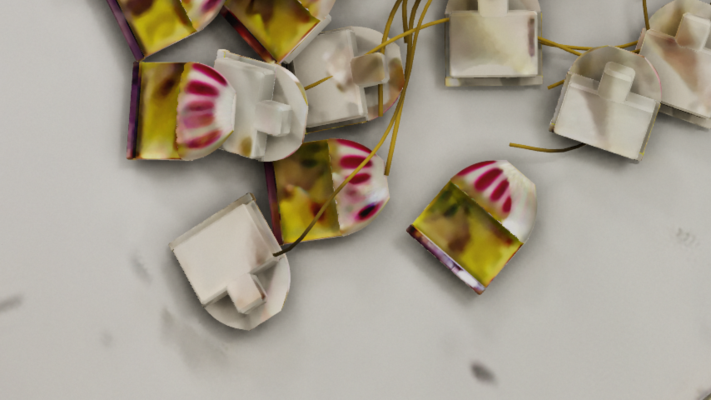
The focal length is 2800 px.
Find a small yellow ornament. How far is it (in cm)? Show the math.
Position in the image: (169, 92)
Edge pixels: (180, 159), (182, 62)
Span in pixels = √((182 - 180)² + (159 - 62)²) = 97 px
Real span ≈ 3.5 cm
Distance from the camera = focal length · real span / span in pixels = 2800 · 3.5 / 97 = 101.0 cm
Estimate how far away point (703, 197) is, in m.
1.00
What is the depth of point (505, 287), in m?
1.00
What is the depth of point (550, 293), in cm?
99.7
